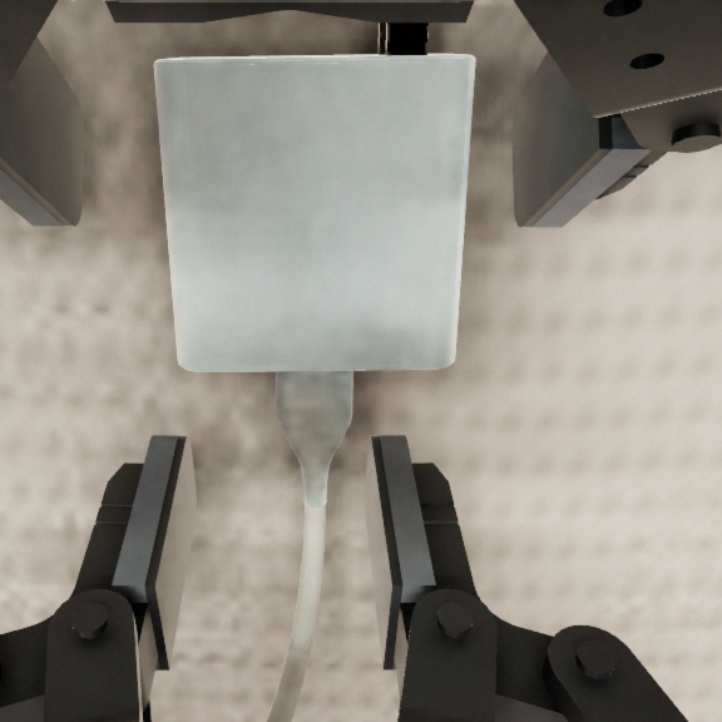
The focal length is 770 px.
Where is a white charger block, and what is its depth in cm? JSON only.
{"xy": [296, 158], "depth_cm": 11.9}
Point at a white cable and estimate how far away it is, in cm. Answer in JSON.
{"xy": [312, 553], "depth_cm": 15.6}
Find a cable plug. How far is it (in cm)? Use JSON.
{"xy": [319, 399], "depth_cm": 14.6}
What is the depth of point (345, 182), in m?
0.120
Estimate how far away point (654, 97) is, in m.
0.066
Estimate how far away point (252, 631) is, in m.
0.190
